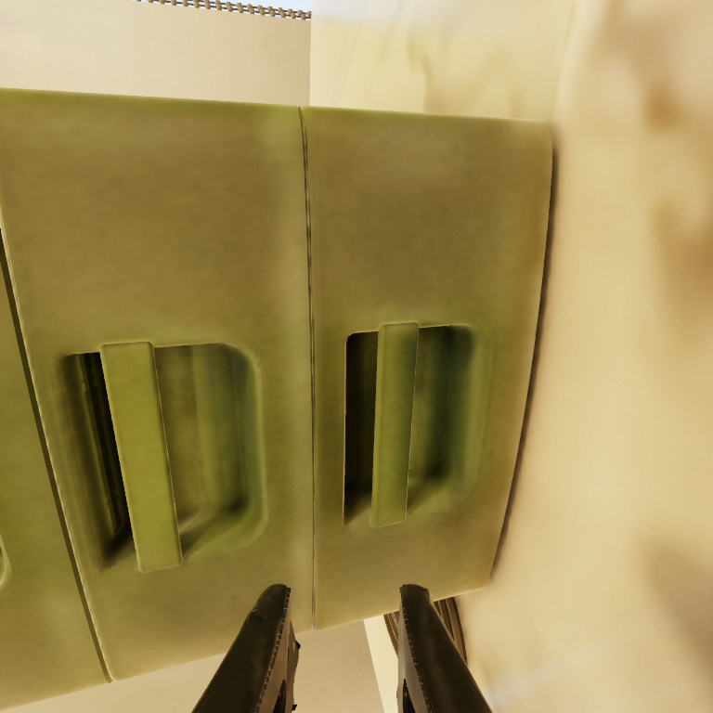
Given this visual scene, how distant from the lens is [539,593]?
14.9 cm

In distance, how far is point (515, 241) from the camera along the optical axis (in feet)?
0.409

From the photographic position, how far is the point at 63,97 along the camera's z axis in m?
0.093

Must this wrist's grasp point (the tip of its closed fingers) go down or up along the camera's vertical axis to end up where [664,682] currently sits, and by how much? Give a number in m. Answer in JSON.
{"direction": "down", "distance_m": 0.025}

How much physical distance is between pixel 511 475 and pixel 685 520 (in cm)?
5.5

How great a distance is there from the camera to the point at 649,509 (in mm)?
108

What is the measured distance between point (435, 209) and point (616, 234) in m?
0.041

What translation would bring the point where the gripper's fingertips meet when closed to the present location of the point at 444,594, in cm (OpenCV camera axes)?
(3.3, 3.5, 7.7)

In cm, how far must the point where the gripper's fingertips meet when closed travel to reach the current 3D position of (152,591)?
6.5

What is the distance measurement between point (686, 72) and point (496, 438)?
9.6 cm

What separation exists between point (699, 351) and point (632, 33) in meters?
0.068

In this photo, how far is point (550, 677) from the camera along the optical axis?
0.484 ft

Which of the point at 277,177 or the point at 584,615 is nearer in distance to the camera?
the point at 277,177

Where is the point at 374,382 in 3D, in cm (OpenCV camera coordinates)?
(0.5, 0.7, 13.9)

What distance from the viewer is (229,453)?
0.439ft

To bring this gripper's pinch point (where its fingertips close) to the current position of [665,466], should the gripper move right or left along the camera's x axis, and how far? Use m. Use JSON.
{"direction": "right", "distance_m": 0.068}

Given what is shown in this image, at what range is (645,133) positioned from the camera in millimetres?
100

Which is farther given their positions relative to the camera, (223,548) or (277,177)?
(223,548)

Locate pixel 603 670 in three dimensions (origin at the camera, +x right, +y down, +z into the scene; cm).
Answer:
(6.4, 8.2, 12.6)

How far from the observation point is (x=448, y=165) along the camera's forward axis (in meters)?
0.114

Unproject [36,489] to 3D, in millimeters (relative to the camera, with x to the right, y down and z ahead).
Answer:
(-72, 30, 108)

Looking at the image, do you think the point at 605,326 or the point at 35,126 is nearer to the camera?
the point at 35,126

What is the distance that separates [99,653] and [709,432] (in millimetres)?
161

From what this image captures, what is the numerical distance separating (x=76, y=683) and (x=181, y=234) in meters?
0.129

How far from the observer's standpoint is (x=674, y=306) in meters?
0.098
